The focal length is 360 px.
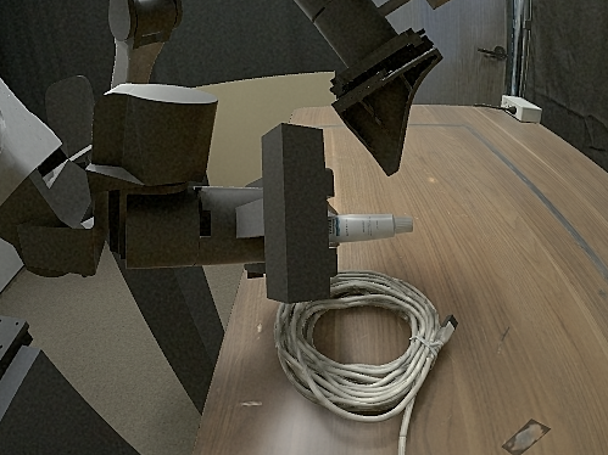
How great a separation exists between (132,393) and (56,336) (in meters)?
0.646

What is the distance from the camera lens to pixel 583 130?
0.747 metres

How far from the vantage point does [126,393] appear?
3.875 feet

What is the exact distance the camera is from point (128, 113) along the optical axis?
0.169 metres

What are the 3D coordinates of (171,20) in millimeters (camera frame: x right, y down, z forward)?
(-184, -300, 424)

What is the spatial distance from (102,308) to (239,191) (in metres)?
1.750

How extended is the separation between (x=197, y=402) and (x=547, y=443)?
42.58 inches

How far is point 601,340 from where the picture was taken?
26.6cm

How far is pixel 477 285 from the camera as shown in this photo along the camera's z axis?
0.359m

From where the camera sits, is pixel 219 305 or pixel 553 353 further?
pixel 219 305

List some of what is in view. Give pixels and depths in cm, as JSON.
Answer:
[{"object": "white box", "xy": [514, 107], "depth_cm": 87.4}, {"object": "toothpaste tube", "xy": [364, 229], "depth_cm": 33.8}]

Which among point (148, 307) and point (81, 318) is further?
point (81, 318)

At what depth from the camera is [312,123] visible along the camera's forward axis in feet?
2.946

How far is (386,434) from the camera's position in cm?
23.3

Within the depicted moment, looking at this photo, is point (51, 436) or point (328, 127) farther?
point (328, 127)

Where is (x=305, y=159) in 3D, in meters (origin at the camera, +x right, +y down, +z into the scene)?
(0.001, -0.034, 0.179)

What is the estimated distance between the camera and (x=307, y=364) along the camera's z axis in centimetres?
27.5

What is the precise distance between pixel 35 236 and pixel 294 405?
22.8 cm
